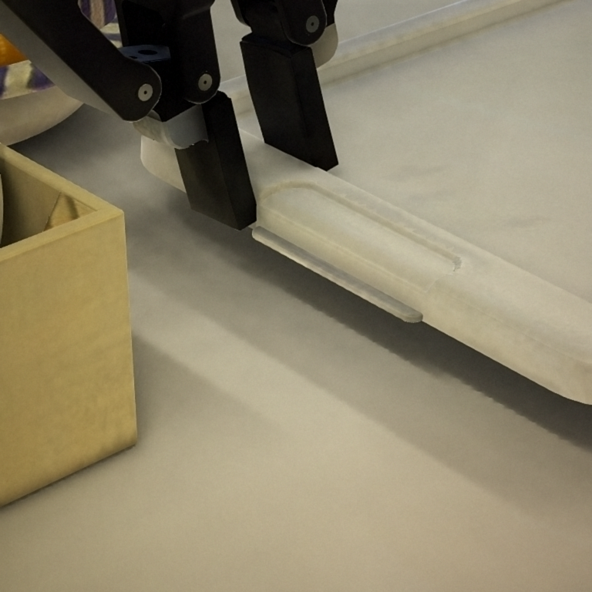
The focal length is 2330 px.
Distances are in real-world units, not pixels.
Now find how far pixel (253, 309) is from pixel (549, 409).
9.0 cm

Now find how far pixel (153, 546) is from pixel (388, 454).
6.5 cm

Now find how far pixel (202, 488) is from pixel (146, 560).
3.1 cm

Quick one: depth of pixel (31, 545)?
52.7 cm

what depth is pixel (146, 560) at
52.1 cm

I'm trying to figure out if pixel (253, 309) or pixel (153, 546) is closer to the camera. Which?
pixel (153, 546)

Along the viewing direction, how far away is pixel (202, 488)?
54.6 cm

